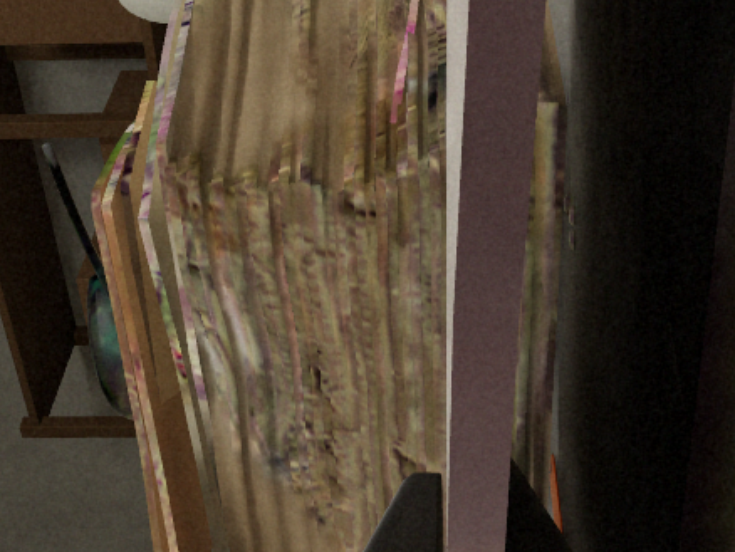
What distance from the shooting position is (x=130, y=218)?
484mm

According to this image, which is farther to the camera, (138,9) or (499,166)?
(138,9)

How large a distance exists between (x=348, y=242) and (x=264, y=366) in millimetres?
75

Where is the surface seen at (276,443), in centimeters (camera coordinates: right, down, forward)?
(-3.9, 7.1, 53.3)

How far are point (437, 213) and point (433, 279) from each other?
0.029 meters

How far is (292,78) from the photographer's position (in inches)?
20.06

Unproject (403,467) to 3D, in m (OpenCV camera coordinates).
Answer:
(0.015, 0.081, 0.532)

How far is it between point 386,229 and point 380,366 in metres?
0.067

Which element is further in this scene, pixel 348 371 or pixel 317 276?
pixel 348 371

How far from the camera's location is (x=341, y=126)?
1.602 ft

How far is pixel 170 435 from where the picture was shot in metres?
0.528

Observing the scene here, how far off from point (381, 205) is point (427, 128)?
0.034m

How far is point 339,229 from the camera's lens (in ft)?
1.512

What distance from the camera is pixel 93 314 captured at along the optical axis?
59.3 centimetres

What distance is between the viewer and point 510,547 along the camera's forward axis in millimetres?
89

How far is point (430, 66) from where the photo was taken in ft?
1.612

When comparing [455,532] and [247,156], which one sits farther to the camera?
[247,156]
